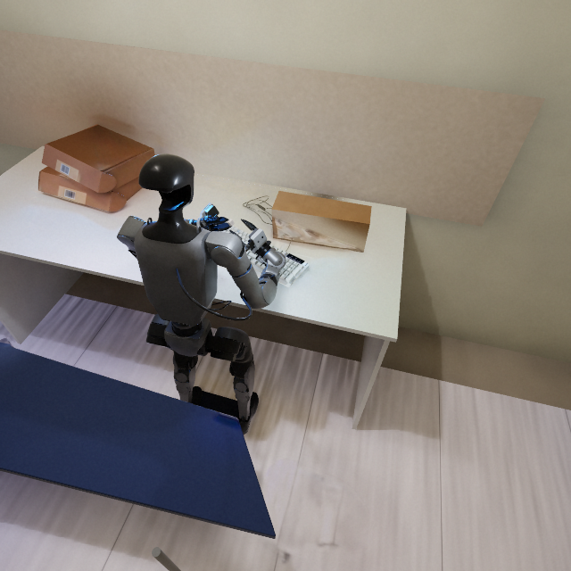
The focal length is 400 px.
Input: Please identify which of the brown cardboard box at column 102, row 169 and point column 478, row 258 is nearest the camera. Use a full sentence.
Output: Out of the brown cardboard box at column 102, row 169 and point column 478, row 258, closest to the camera is the brown cardboard box at column 102, row 169.
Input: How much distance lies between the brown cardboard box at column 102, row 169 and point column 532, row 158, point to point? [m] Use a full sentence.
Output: As the crow flies, the brown cardboard box at column 102, row 169 to point column 532, row 158 is 1.62 metres.
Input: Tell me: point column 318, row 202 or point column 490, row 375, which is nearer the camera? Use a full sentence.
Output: Between point column 490, row 375 and point column 318, row 202, the nearer to the camera turns out to be point column 318, row 202.
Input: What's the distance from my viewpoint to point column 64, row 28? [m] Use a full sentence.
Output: Point column 64, row 28 appears at a camera distance of 1.54 metres.
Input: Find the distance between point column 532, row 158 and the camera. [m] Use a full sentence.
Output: The distance between the lens and point column 532, row 158 is 1.45 metres.
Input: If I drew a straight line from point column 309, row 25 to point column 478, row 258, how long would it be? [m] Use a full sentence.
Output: The estimated distance from point column 478, row 258 to point column 309, row 25 is 1.20 metres.
